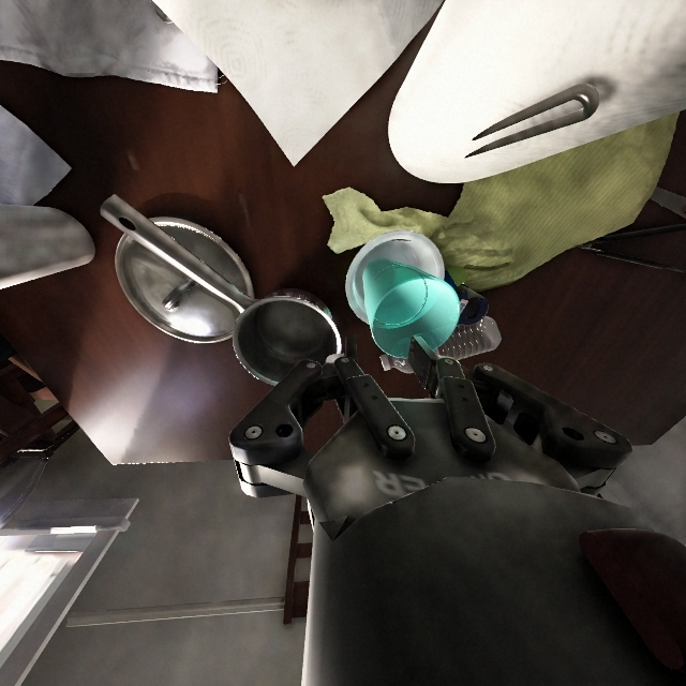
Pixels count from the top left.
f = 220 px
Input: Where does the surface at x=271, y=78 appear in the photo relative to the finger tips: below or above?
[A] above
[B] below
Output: A
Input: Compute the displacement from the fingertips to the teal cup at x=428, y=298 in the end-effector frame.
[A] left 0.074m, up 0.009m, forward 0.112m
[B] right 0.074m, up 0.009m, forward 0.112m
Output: B
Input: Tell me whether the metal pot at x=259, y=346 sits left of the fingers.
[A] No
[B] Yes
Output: B
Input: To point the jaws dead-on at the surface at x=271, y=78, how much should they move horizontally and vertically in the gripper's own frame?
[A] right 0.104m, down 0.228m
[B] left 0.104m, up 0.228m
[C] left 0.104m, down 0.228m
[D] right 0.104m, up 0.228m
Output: B
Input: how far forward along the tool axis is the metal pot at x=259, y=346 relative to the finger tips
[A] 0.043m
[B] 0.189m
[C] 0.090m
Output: B
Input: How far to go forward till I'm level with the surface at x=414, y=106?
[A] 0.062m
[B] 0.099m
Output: B
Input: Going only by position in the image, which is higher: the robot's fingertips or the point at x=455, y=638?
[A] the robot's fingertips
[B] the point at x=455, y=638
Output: A
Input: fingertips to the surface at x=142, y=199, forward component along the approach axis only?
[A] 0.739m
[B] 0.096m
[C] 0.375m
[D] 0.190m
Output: D
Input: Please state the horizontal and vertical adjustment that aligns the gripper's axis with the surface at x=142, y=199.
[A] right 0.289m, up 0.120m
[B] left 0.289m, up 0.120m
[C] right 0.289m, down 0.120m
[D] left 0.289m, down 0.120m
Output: B
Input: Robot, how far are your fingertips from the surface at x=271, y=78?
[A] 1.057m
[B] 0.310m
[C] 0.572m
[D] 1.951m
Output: B
